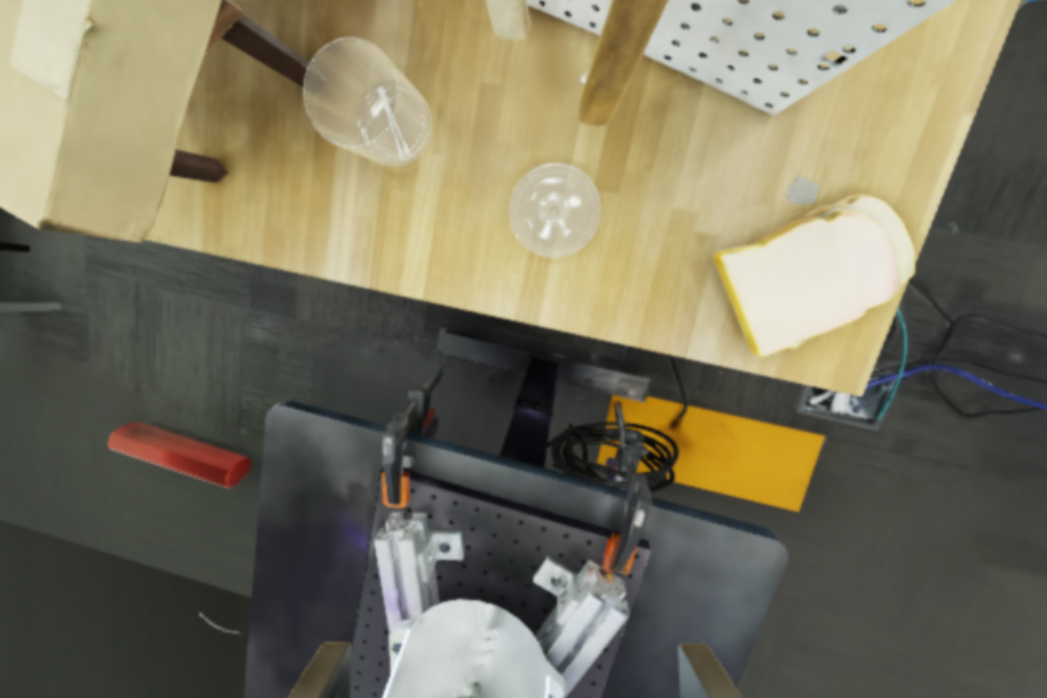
What gripper opening do I need for the clear lid at (549, 220) (centimetres)?
9.2
